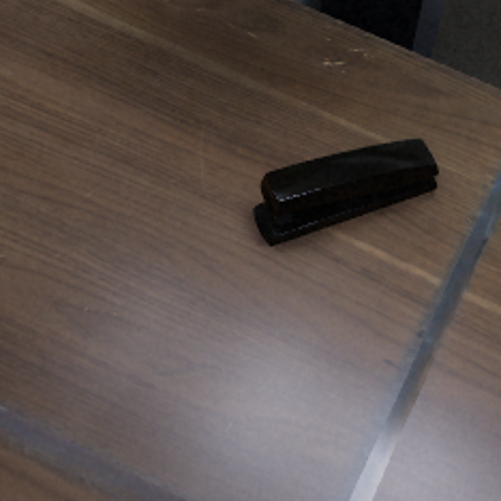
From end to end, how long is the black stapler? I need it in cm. 15.3 centimetres
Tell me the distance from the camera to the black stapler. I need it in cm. 63.4 centimetres
